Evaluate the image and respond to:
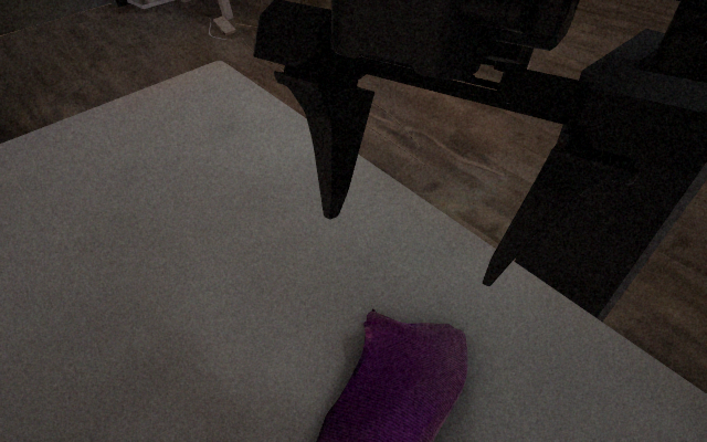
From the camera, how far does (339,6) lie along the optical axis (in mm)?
122

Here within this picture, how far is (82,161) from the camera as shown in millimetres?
554

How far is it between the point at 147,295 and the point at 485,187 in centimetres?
139.1

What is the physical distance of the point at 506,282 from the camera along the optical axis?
383 mm

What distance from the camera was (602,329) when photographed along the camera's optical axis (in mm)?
346

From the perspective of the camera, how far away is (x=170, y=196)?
1.625ft

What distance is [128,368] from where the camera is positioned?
0.350 m

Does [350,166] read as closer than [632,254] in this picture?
Yes

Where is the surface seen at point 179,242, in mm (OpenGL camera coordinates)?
(-185, -23, -443)

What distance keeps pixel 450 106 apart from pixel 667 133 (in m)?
1.955

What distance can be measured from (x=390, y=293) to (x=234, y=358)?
14.6cm

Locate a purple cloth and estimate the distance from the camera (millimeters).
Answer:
(432, 365), 308 millimeters

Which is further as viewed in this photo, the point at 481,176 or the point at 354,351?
the point at 481,176

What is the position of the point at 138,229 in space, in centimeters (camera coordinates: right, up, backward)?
(-23.7, -0.9, -46.1)

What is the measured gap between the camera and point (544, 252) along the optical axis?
0.621 meters

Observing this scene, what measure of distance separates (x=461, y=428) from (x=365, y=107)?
0.770 feet

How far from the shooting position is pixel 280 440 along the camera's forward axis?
11.96 inches

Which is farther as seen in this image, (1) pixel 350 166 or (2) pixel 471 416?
(2) pixel 471 416
